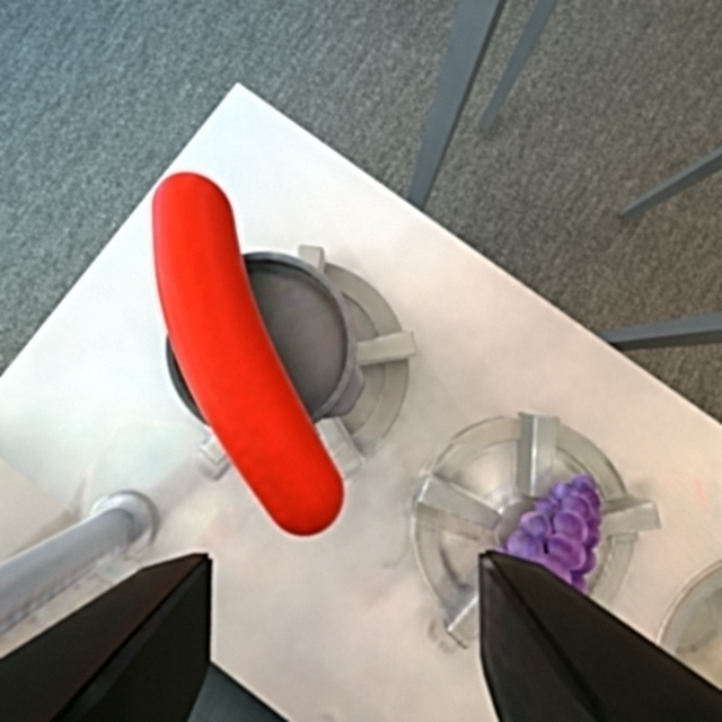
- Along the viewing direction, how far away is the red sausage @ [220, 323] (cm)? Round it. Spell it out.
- Nine centimetres.
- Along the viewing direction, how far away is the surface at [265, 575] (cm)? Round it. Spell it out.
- Twenty centimetres.
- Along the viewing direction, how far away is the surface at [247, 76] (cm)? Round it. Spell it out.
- Seventy-five centimetres.
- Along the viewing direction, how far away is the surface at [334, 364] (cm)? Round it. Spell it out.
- Twelve centimetres.
